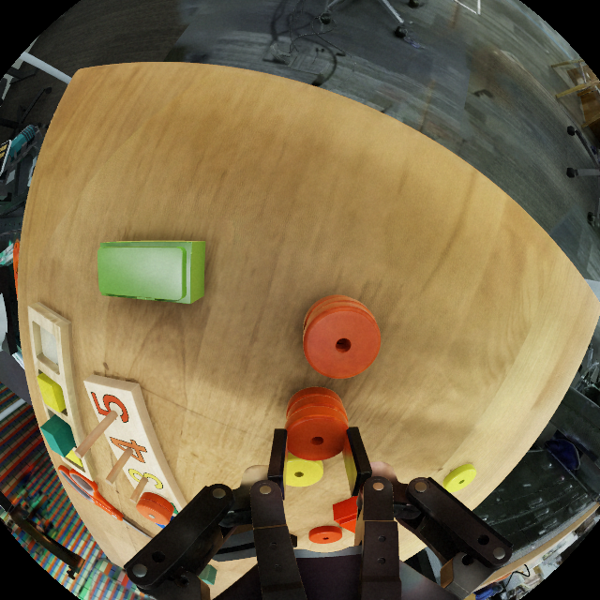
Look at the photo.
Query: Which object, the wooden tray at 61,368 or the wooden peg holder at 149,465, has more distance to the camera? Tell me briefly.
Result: That would be the wooden peg holder.
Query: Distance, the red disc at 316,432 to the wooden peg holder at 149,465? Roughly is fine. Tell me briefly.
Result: Estimated: 16 centimetres.
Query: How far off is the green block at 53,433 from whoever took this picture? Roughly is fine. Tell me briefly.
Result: I'd estimate 14 centimetres.
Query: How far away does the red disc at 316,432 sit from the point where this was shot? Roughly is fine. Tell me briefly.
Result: Roughly 12 centimetres.
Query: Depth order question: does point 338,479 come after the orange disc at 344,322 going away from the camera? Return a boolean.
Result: true
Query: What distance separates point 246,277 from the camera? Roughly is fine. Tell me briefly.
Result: Its depth is about 14 centimetres.
